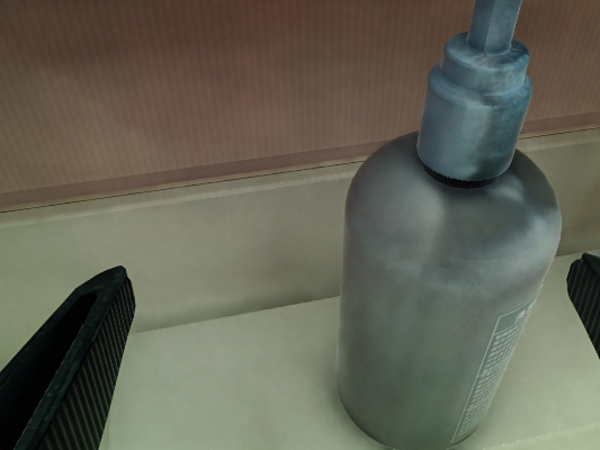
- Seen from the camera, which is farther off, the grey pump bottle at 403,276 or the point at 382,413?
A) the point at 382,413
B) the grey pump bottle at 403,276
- A
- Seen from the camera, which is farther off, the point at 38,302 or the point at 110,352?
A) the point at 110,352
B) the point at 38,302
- B
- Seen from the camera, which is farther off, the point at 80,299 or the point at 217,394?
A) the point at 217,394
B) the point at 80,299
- A
